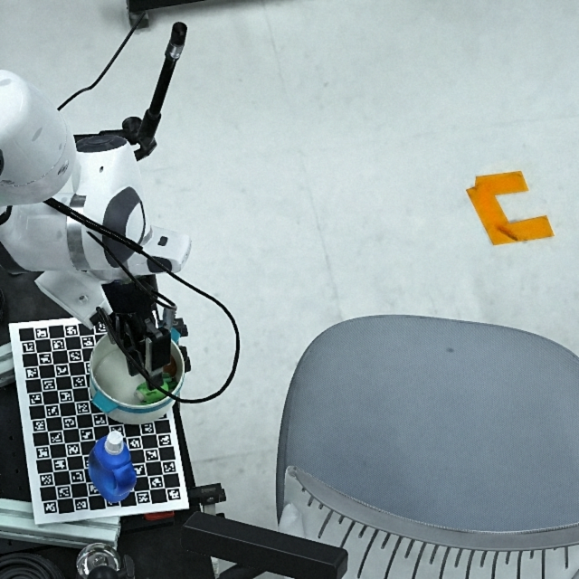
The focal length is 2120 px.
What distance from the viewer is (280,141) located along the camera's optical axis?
161.52 inches

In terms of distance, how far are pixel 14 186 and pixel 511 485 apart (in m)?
1.08

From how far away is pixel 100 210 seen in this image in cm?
254.2

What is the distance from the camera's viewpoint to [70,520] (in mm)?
2735

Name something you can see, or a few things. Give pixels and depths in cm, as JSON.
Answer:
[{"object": "blue bottle", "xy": [119, 470], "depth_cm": 267.9}]

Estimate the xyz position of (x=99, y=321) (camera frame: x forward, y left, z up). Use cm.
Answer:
(262.6, 23.5, -4.0)

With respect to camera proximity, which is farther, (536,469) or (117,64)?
(117,64)

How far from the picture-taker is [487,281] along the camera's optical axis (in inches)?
155.82

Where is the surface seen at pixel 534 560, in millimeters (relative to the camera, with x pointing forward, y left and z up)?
(2890, -333, -369)

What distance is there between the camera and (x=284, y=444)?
3.14 m

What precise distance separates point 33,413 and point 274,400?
3.407 feet

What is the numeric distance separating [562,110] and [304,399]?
1.24 meters

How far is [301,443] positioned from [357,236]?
0.93 metres

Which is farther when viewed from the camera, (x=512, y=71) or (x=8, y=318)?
(x=512, y=71)

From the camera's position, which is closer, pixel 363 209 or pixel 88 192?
pixel 88 192

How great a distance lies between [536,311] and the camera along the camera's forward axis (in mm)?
3929

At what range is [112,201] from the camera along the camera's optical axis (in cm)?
255.5

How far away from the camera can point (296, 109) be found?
4.15m
